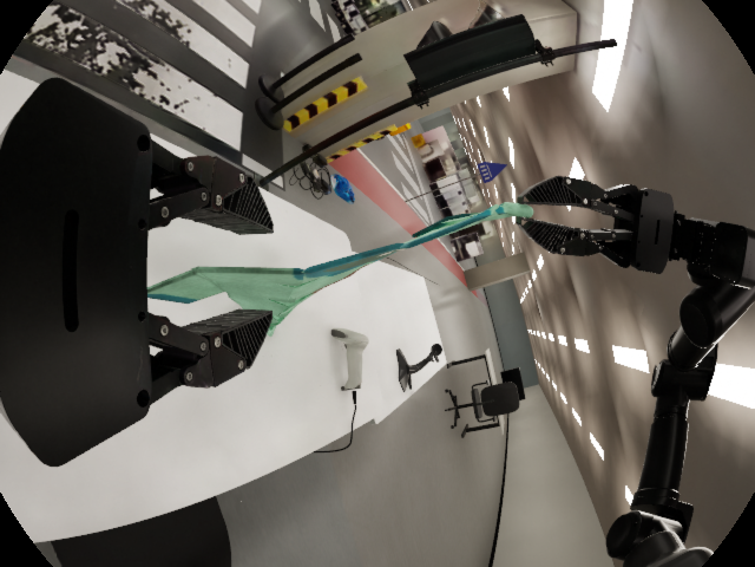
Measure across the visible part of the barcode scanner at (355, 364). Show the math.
Real span ≈ 14.7 cm
Opposite edges: (349, 329), (359, 388)
Apparent span = √((359 − 349)² + (388 − 329)²) = 60 px
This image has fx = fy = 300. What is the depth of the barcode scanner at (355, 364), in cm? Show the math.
Depth = focal length × real span / apparent span = 300 × 14.7 / 60 = 73.5 cm
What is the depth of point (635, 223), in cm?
20.5
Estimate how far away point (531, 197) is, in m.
0.24
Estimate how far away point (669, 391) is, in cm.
33.0
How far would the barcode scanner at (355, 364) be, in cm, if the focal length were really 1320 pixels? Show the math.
Depth = focal length × real span / apparent span = 1320 × 14.7 / 60 = 323.4 cm
